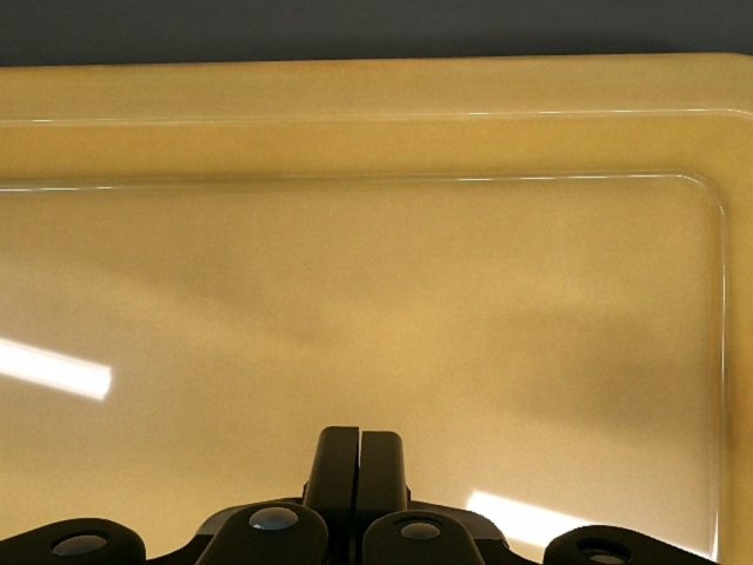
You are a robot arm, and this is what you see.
### Along the tool's up/down axis, how far is point (450, 117) from the gripper's pointing line in cm? Format: JSON Use signs: + is down.
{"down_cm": -6.9}

### Along the tool's up/down axis, how far is point (682, 326) from the gripper's pointing line in cm? Format: JSON Count down as positive.
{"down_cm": -1.6}

### Along the tool's up/down axis, how far is point (548, 532) from the gripper's pointing line in cm? Format: JSON Positive means down.
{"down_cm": 4.0}

### so is point (682, 326) left of the tool tip or what
Format: JSON
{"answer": false}

